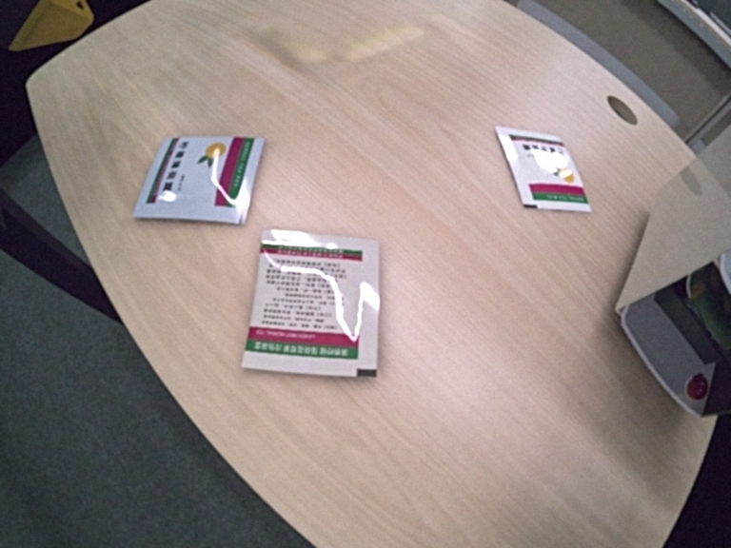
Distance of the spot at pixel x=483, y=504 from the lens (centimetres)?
16.0
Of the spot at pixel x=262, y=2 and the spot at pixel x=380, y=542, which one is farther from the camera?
spot at pixel x=262, y=2
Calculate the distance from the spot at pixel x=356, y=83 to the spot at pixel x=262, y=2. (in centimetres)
20.1
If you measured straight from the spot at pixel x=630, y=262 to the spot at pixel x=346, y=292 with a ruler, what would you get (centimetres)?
23.1
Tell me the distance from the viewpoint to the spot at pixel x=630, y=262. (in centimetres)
23.4
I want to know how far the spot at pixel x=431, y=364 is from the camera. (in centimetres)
18.8
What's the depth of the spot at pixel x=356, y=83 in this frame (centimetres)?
26.9
